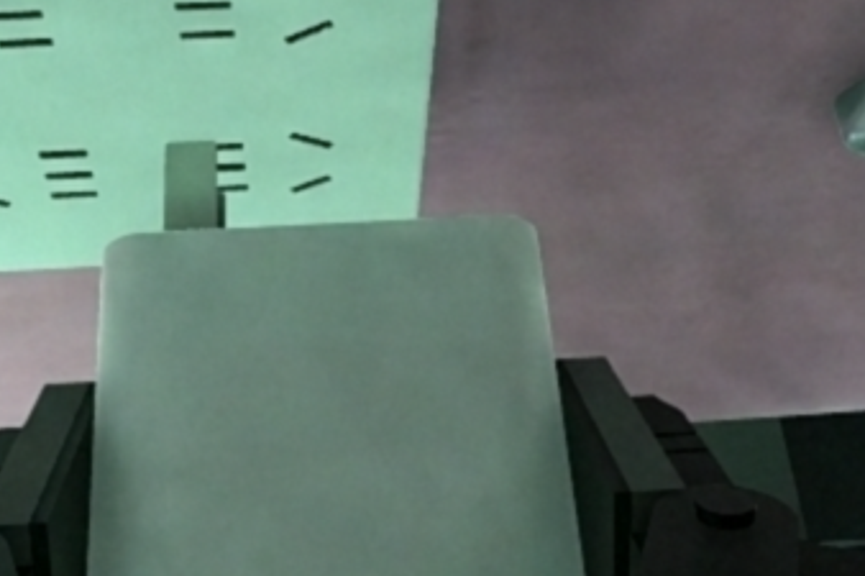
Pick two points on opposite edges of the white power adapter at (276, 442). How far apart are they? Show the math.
Real size ≈ 4.9 cm
Edges: (94, 442), (564, 442)
Size in the image = 564 - 94 = 470 px
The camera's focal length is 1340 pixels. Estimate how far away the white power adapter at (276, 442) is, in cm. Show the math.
Distance = focal length × real size / size in the image = 1340 × 4.9 / 470 = 14.0 cm
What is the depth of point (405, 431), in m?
0.139
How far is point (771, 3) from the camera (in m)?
0.243
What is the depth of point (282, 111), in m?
0.210
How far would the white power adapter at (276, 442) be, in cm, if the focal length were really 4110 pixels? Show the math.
Distance = focal length × real size / size in the image = 4110 × 4.9 / 470 = 42.8 cm
